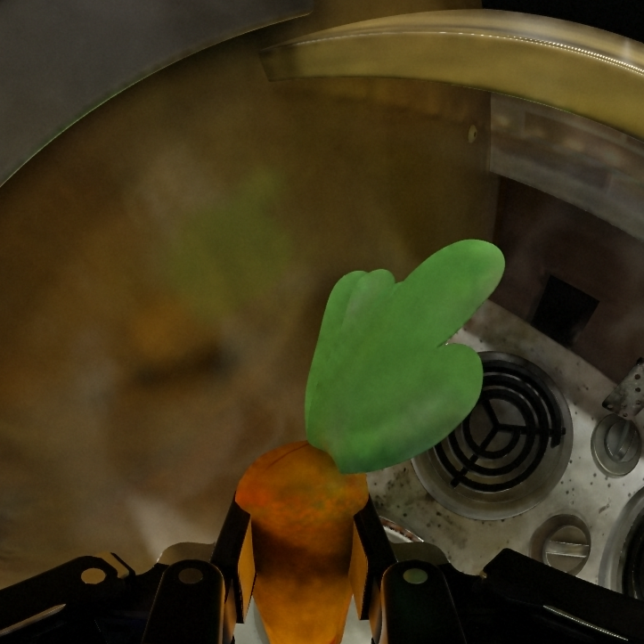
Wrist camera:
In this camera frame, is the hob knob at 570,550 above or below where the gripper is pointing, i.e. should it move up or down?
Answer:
down
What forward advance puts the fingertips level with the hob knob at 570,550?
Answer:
about 0.036 m
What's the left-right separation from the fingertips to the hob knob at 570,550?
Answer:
right: 0.174 m
